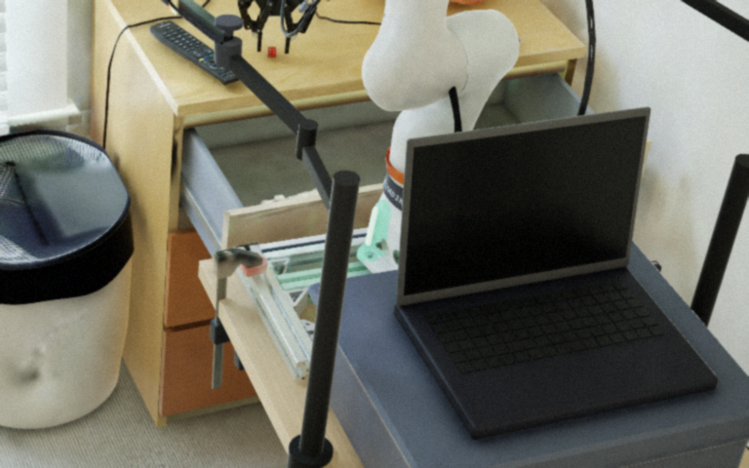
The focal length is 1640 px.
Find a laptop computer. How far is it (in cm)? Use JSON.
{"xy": [489, 317], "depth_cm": 213.8}
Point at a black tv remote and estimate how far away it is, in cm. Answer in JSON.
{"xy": [194, 45], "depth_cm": 285.5}
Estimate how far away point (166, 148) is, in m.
2.845
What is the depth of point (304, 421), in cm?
214.6
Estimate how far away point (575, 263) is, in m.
2.222
